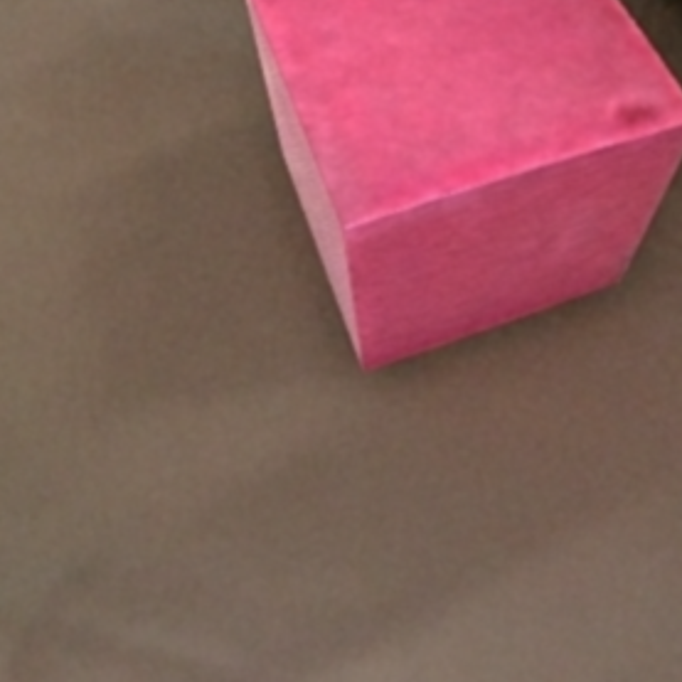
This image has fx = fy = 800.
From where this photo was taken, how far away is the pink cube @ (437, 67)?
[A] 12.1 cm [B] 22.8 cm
[A]
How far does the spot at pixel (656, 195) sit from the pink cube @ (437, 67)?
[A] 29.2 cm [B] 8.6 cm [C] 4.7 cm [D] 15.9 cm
[C]
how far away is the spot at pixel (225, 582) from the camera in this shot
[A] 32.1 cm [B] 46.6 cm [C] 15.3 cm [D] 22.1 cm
[C]
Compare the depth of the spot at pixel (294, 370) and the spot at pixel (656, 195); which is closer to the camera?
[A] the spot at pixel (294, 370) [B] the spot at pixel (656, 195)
[B]
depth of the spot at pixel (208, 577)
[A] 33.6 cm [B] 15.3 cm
[B]
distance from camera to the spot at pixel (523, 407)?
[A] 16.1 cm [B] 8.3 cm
[A]
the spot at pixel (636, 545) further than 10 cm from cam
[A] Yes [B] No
[A]
